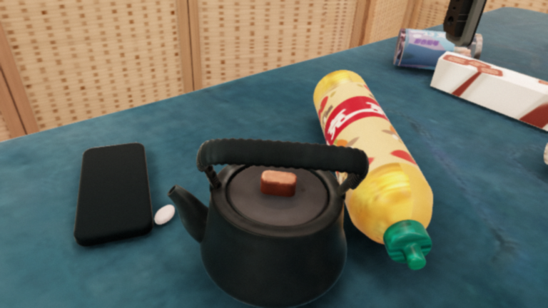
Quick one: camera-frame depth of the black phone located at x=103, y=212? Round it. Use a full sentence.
The z-distance from the camera to the black phone located at x=103, y=212 is 0.27 m.

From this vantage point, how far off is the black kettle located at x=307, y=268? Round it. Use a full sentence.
The range from the camera to the black kettle located at x=307, y=268 is 0.21 m.

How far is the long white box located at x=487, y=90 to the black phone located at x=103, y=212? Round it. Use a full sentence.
The black phone located at x=103, y=212 lies at a distance from the long white box located at x=487, y=90 of about 0.45 m.

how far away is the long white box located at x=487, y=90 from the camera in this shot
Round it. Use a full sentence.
The long white box located at x=487, y=90 lies at roughly 0.47 m from the camera.

